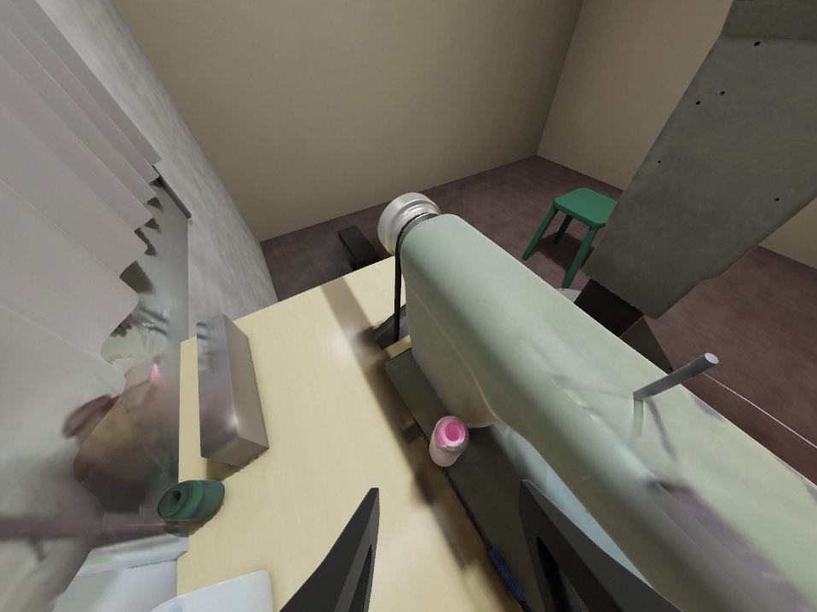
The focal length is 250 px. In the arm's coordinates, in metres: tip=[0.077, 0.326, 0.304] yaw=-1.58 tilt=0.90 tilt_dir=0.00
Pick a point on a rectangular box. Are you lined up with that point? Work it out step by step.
Rectangular box: pixel (227, 443)
Where the gripper would land if it went straight down: (433, 509)
Offset right in the picture ~ -0.212 m
Offset up in the picture ~ 0.050 m
Picture right, in the arm's axes = (cos(yaw), sin(yaw)) = (cos(-1.58), sin(-1.58)) = (-0.009, -1.000)
Picture up, in the arm's axes = (-sin(yaw), cos(yaw)) = (1.000, -0.009)
Move = offset right * picture right + offset up * picture up = -0.212 * (-0.009, -1.000) + 0.050 * (1.000, -0.009) = (0.052, 0.212) m
New position = tip + move = (0.077, 0.326) + (0.052, 0.212) = (0.129, 0.538) m
Length of the move = sqrt(0.052**2 + 0.212**2) = 0.218 m
Lined up (within 0.02 m)? 0.218 >= 0.02, so no
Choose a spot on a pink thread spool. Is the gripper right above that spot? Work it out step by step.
Pink thread spool: pixel (450, 443)
Where the gripper would land if it went straight down: (433, 509)
Offset right in the picture ~ 0.013 m
Offset up in the picture ~ 0.042 m
Picture right, in the arm's axes = (cos(yaw), sin(yaw)) = (cos(-1.58), sin(-1.58)) = (-0.009, -1.000)
Picture up, in the arm's axes = (-sin(yaw), cos(yaw)) = (1.000, -0.009)
Move = offset right * picture right + offset up * picture up = 0.013 * (-0.009, -1.000) + 0.042 * (1.000, -0.009) = (0.042, -0.013) m
New position = tip + move = (0.077, 0.326) + (0.042, -0.013) = (0.119, 0.313) m
Length of the move = sqrt(0.042**2 + (-0.013)**2) = 0.044 m
Lined up (within 0.02 m)? 0.044 >= 0.02, so no
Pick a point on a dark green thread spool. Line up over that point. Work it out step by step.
Dark green thread spool: pixel (177, 498)
Where the gripper would land if it went straight down: (433, 509)
Offset right in the picture ~ -0.254 m
Offset up in the picture ~ 0.007 m
Picture right, in the arm's axes = (cos(yaw), sin(yaw)) = (cos(-1.58), sin(-1.58)) = (-0.009, -1.000)
Picture up, in the arm's axes = (-sin(yaw), cos(yaw)) = (1.000, -0.009)
Move = offset right * picture right + offset up * picture up = -0.254 * (-0.009, -1.000) + 0.007 * (1.000, -0.009) = (0.009, 0.254) m
New position = tip + move = (0.077, 0.326) + (0.009, 0.254) = (0.086, 0.580) m
Length of the move = sqrt(0.009**2 + 0.254**2) = 0.254 m
Lined up before moving (within 0.02 m)? 0.254 >= 0.02, so no
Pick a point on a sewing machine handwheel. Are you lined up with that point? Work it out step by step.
Sewing machine handwheel: pixel (404, 206)
Where the gripper would land if it went straight down: (433, 509)
Offset right in the picture ~ -0.032 m
Offset up in the picture ~ 0.253 m
Picture right, in the arm's axes = (cos(yaw), sin(yaw)) = (cos(-1.58), sin(-1.58)) = (-0.009, -1.000)
Picture up, in the arm's axes = (-sin(yaw), cos(yaw)) = (1.000, -0.009)
Move = offset right * picture right + offset up * picture up = -0.032 * (-0.009, -1.000) + 0.253 * (1.000, -0.009) = (0.253, 0.030) m
New position = tip + move = (0.077, 0.326) + (0.253, 0.030) = (0.330, 0.356) m
Length of the move = sqrt(0.253**2 + 0.030**2) = 0.255 m
Lined up (within 0.02 m)? 0.255 >= 0.02, so no
